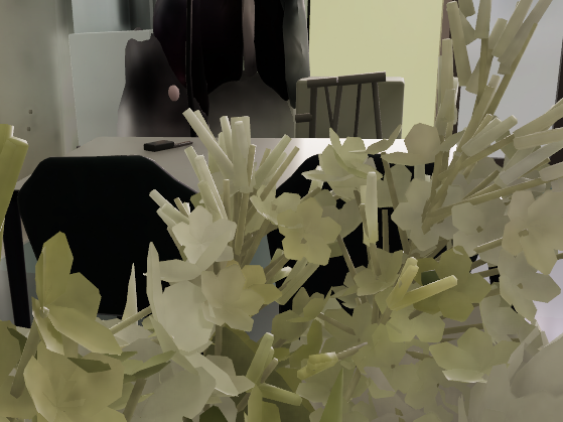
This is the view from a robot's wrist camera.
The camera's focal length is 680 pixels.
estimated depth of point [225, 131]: 10.2 cm
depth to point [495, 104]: 8.9 cm
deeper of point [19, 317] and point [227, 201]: Point [19, 317]
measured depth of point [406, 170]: 9.8 cm
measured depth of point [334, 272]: 151.2 cm
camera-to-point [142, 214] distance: 146.7 cm
